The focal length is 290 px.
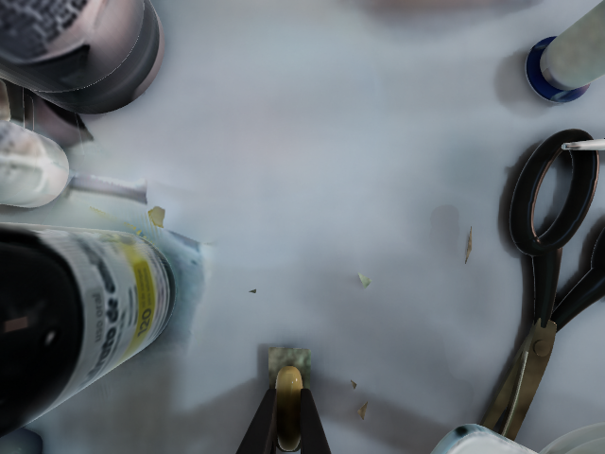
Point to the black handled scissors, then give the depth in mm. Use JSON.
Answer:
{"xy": [545, 280], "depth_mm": 120}

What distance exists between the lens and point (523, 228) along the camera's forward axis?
0.393 feet

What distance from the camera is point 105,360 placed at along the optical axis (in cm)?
8.0

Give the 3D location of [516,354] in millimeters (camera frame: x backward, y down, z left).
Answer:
(-123, 54, -91)

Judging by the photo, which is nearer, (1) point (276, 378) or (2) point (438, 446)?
(2) point (438, 446)

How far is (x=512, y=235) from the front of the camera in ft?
0.41

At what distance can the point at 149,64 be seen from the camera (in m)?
0.12

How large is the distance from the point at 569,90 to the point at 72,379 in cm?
20.9

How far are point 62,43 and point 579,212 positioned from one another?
197 millimetres

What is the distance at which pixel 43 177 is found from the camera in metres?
0.12

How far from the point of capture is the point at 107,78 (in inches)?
4.48

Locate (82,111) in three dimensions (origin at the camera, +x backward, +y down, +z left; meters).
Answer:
(-0.126, -0.050, 0.096)

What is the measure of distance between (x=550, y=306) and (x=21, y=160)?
21.9 cm

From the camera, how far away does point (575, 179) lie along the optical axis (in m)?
0.12

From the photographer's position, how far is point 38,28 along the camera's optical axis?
8.2 cm

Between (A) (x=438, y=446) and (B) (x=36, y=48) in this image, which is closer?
(A) (x=438, y=446)

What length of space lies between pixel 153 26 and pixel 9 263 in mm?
110

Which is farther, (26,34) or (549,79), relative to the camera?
(549,79)

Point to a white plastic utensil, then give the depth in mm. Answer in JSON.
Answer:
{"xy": [593, 147], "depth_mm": 113}
